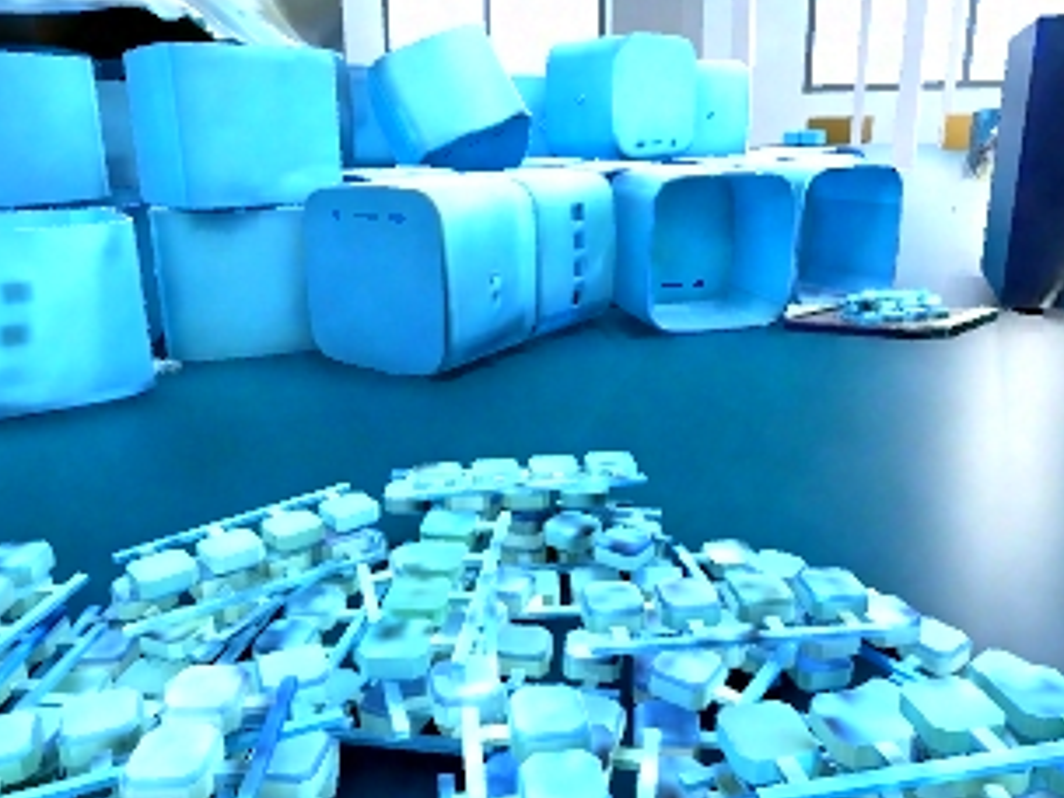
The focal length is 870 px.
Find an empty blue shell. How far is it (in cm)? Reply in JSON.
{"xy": [726, 239], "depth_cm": 47.5}
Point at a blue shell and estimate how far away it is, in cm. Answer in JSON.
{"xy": [78, 341], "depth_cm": 30.9}
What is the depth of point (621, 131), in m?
0.533
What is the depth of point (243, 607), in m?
0.169
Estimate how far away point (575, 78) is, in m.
0.547
